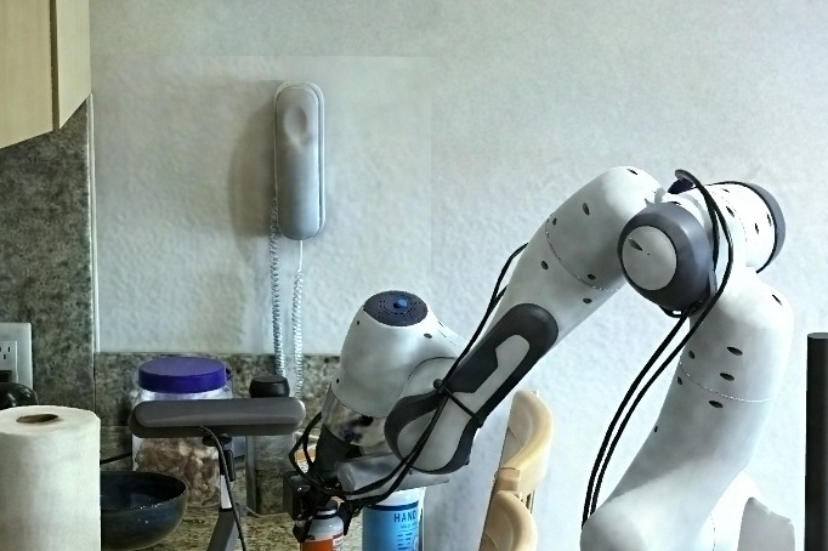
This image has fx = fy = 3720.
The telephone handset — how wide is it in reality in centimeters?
6
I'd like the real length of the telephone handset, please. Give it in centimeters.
21
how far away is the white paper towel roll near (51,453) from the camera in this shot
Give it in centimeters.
403
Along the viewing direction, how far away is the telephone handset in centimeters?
503
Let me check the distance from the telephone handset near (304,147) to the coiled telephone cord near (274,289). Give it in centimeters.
21
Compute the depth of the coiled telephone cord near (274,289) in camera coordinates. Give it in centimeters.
511
